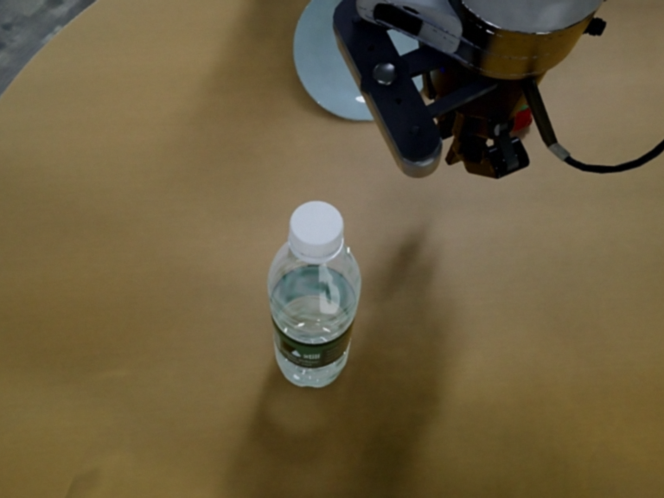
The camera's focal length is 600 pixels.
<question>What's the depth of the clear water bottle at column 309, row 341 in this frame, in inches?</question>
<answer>16.3 in</answer>
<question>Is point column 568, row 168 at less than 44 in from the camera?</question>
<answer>Yes</answer>
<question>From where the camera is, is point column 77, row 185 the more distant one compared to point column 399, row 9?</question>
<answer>Yes</answer>
